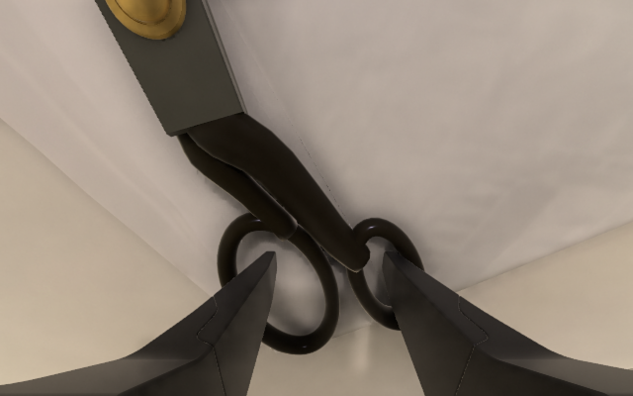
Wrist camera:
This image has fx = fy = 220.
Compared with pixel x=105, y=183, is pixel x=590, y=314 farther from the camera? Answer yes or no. yes
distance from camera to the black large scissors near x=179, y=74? about 60mm
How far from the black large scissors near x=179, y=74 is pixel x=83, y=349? about 177mm
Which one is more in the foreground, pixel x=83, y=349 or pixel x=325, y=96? pixel x=325, y=96
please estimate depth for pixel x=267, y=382 about 147mm
